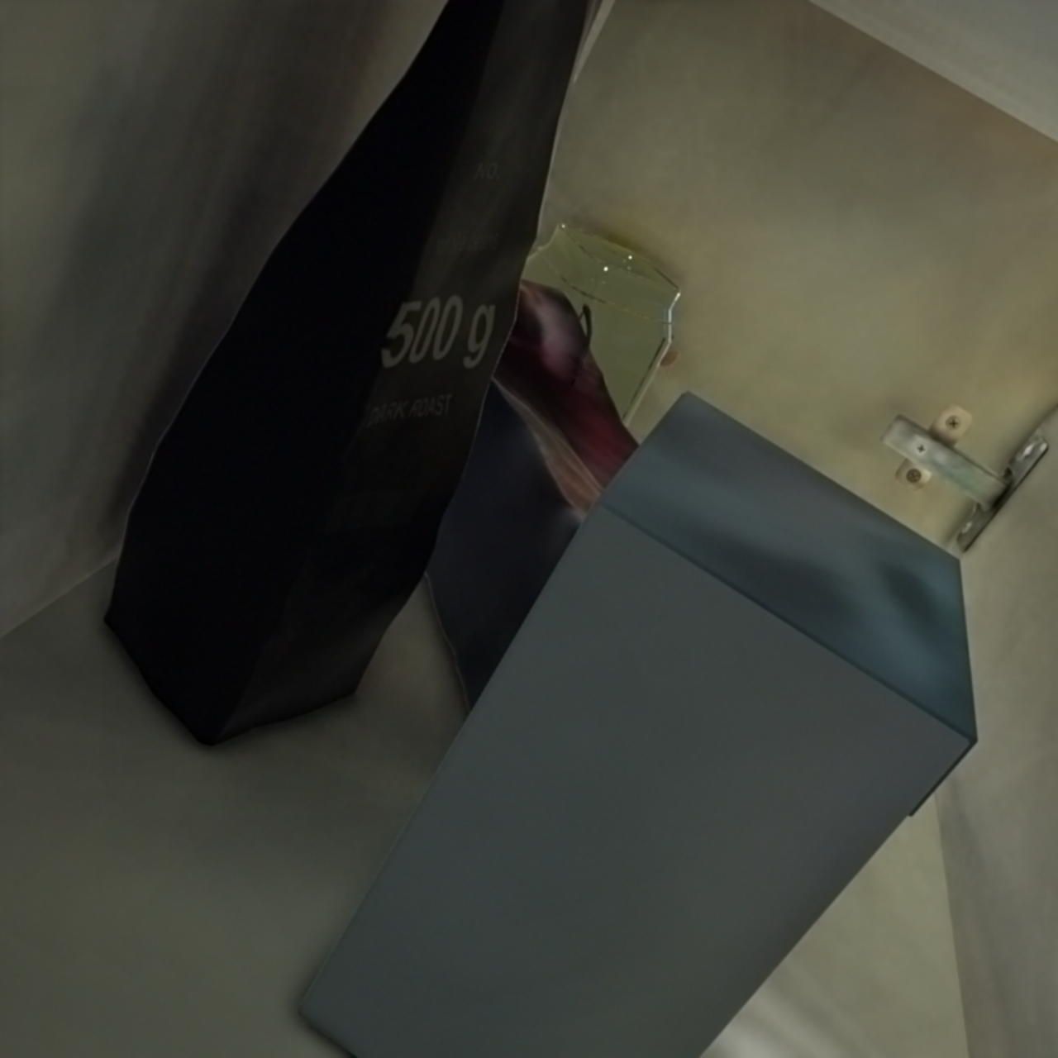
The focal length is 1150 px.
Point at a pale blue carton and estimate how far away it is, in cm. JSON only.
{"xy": [610, 898], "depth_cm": 19.9}
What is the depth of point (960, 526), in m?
0.587
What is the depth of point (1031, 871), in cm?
37.0
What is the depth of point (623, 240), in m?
0.575
